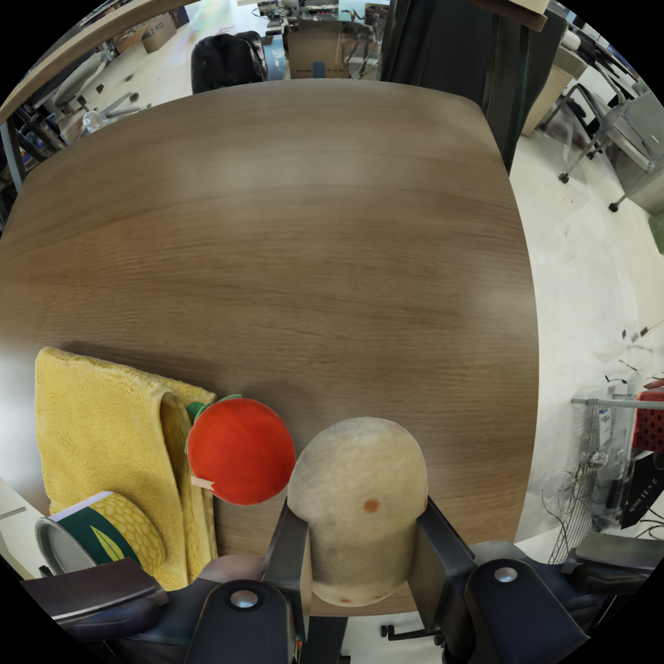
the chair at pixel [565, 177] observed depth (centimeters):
94.7
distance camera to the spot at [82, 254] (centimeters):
15.9
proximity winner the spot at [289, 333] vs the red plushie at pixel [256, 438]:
red plushie at pixel [256, 438]
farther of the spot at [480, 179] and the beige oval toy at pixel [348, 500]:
spot at [480, 179]
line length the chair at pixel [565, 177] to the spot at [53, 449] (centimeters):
192.9
